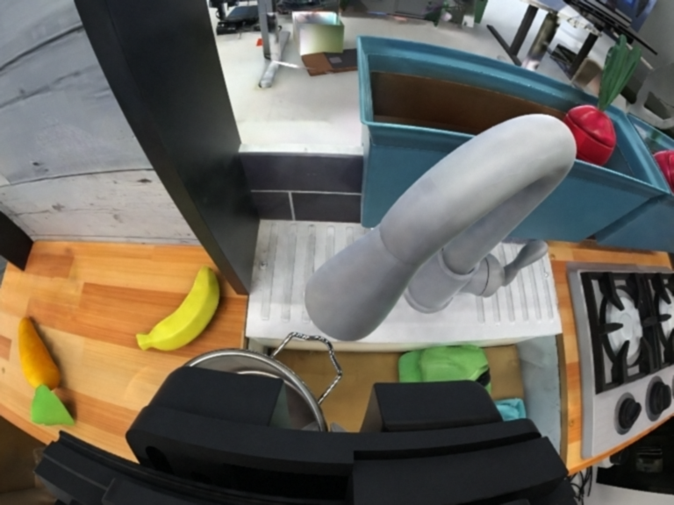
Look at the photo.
1. In the wrist view, how should the gripper be shifted to sit in line with the stove knob at pixel 629,414, in inches?
13.1 in right and 4.1 in down, then it's aligned.
2. how far should the hand go to the side and up or down to be in front of the red radish at pixel 579,120
[inches]
Move the gripper 7.3 in right and 6.7 in up.
3. How far is it from the fingertips to the gray faucet handle, in inches?
It's 6.9 in.
4. how far to strafe and how far to raise or lower to aim at the yellow banana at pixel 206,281
[inches]
About 4.1 in left and 1.2 in up.
5. how far forward must the claw go to be level with the yellow banana
[inches]
About 4.7 in, forward only.
6. Euclidean distance, fingertips → the carrot, in inches?
Around 12.3 in to the carrot.
7. What is the remaining forward travel for the fingers to reach the red radish at pixel 579,120, in inches?
3.1 in or so.
